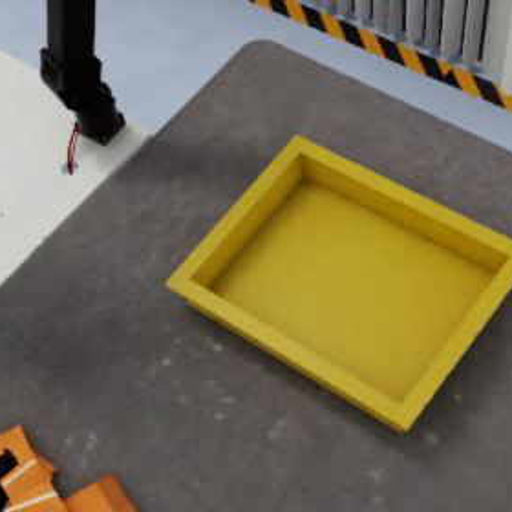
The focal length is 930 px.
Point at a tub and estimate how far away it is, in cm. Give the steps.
Position in the image: (372, 284)
Endpoints: (236, 201), (469, 343)
Size in the image = sqrt((469 - 236)^2 + (343 - 201)^2) = 273 px
Real size ≈ 35.6 cm
Distance from the camera = focal length * real size / size in the image = 930 * 35.6 / 273 = 121.3 cm
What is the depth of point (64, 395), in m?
1.19
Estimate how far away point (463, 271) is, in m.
1.19
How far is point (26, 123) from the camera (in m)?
1.42
